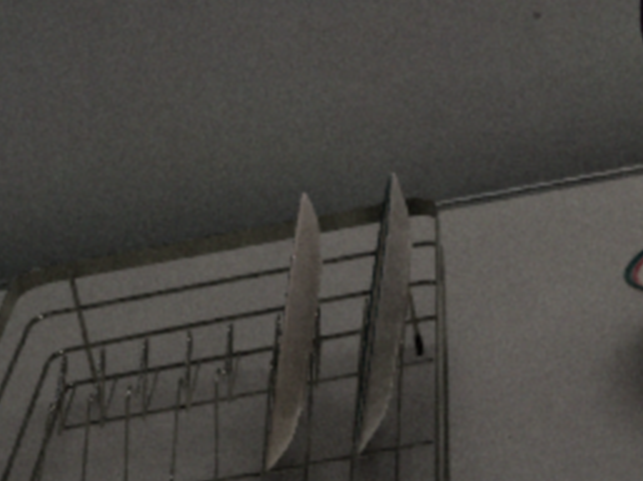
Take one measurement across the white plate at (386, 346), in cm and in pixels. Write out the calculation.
Physical size ≈ 15.3 cm
Edges: (371, 435), (401, 193)
Size in pixels = √((401 − 371)² + (435 − 193)²) = 244 px
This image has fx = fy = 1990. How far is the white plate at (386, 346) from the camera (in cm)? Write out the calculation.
Depth = focal length × physical size / size in pixels = 1990 × 15.3 / 244 = 124.8 cm
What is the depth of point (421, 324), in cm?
148.2
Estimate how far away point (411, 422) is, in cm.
135.4
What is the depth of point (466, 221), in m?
1.635
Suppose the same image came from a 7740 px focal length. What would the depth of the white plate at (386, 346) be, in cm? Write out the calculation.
Depth = focal length × physical size / size in pixels = 7740 × 15.3 / 244 = 485.3 cm
